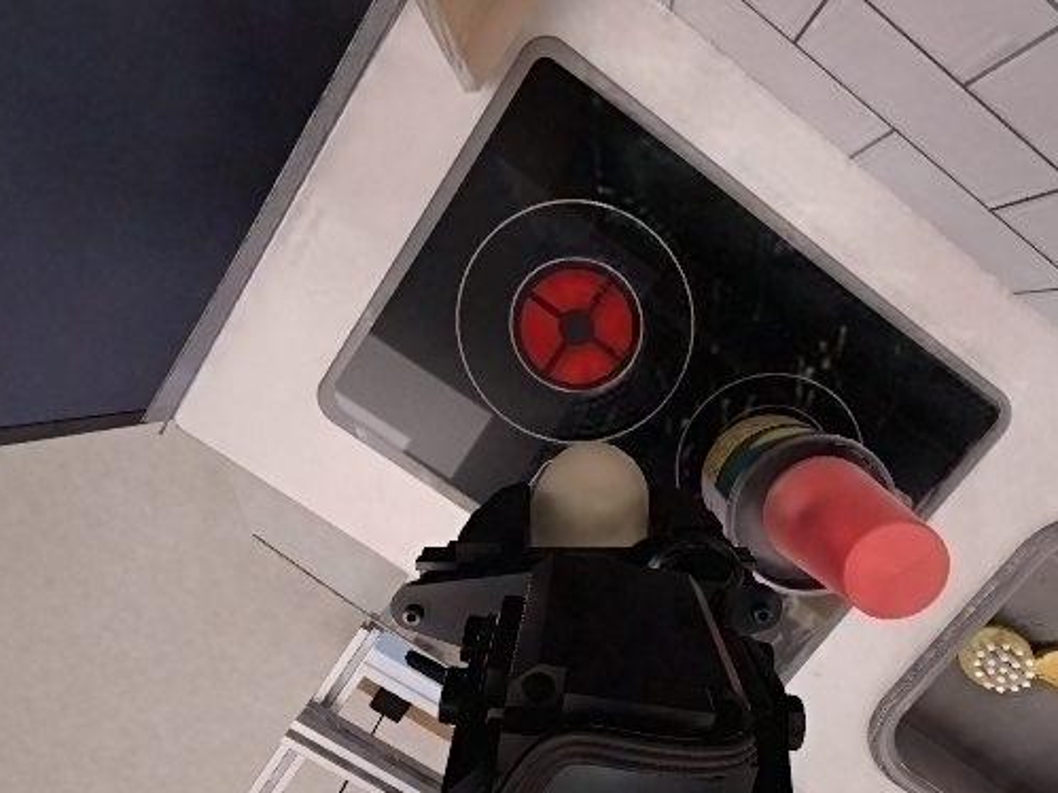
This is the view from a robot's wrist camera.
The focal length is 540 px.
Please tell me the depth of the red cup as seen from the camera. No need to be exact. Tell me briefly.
Depth: 16 cm.
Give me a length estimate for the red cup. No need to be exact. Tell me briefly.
6 cm.
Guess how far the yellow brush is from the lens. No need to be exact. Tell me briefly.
Looks like 33 cm.
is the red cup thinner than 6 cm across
yep
